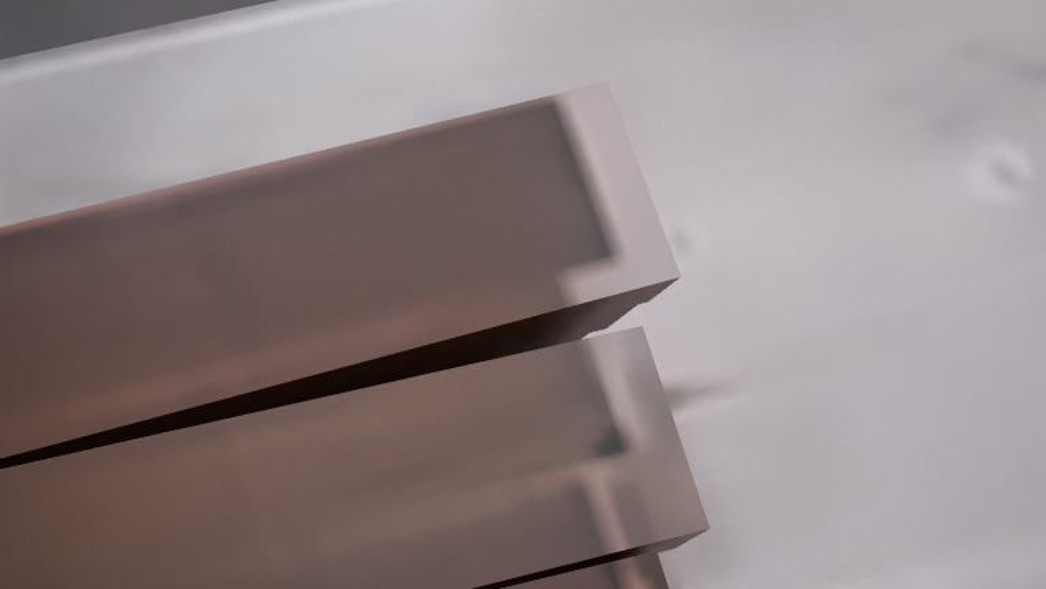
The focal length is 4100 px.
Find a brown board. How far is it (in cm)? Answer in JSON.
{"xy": [277, 322], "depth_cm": 82.8}
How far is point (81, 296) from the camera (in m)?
0.813
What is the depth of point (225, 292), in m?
0.825
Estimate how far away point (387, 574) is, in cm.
82.0
